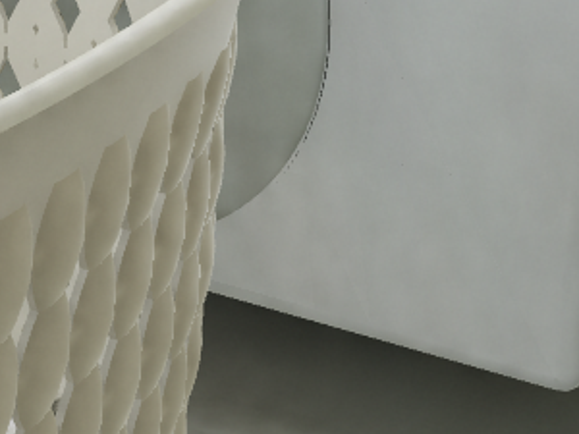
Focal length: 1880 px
Question: Is the distance from the camera to the point at (190,108) greater than the distance to the point at (527,108)? (Y/N)
Answer: N

Question: Is it the point at (186,396) or the point at (512,361) that's closer to the camera? Answer in a sentence.
Answer: Comparing how far the point at (186,396) and the point at (512,361) are from the camera, the nearer is the point at (186,396).

Question: Can you tell how far the point at (255,342) is from the camera, in mm? Answer in a sentence.
Answer: Seen from the camera, the point at (255,342) lies at a depth of 438 mm.

Question: Depth of the point at (556,56) from the viewer, in mm? Tell me briefly.
Answer: The point at (556,56) sits 326 mm from the camera.

Question: Does the gap between the lens and the point at (523,309) exceed 170 mm? (Y/N)
Answer: Y

Question: If I drew a straight line from the point at (255,342) to the point at (186,396), how long would it be, in mm? Answer in a sentence.
Answer: A straight line from the point at (255,342) to the point at (186,396) would be 148 mm long.

